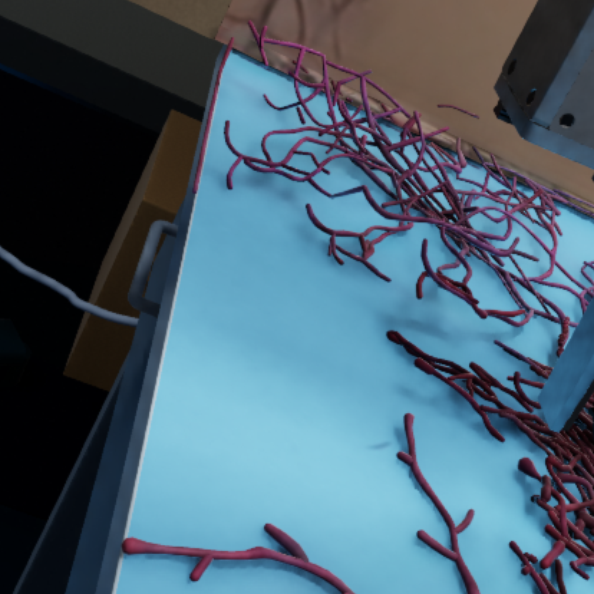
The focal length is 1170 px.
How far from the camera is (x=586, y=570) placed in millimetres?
427

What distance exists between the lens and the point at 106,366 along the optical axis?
1.658 metres

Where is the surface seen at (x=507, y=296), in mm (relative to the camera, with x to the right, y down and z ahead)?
(112, 0, 613)

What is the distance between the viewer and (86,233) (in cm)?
201.8

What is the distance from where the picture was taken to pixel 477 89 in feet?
2.477

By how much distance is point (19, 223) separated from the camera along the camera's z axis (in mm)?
1950

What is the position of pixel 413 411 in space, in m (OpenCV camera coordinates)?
(0.048, 0.046, 0.470)

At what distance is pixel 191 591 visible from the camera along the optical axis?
0.333m

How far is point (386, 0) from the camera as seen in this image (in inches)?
28.63

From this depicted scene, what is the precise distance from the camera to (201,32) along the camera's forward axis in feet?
2.425
